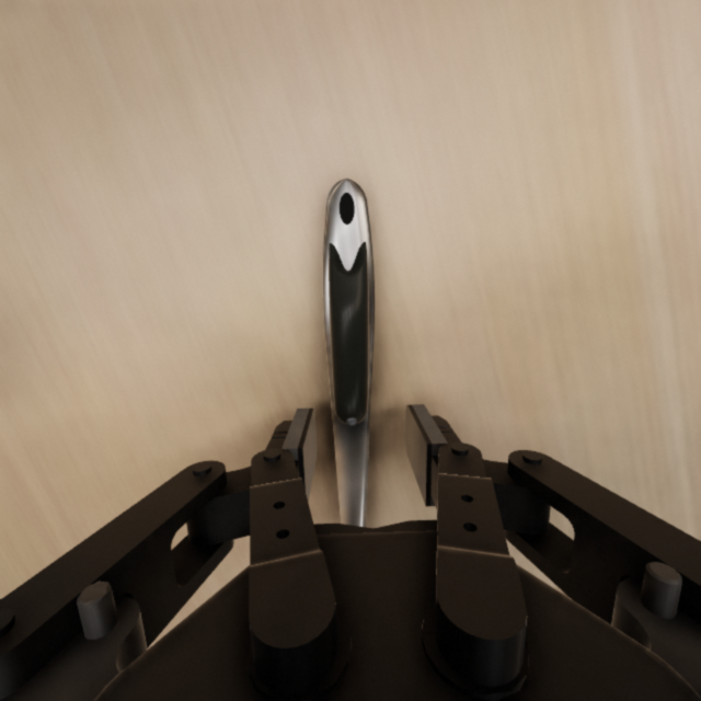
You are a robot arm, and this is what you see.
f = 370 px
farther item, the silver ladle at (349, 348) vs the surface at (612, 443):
the surface at (612, 443)
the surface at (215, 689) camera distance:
5.0 centimeters
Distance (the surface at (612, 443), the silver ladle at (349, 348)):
12.9 centimeters
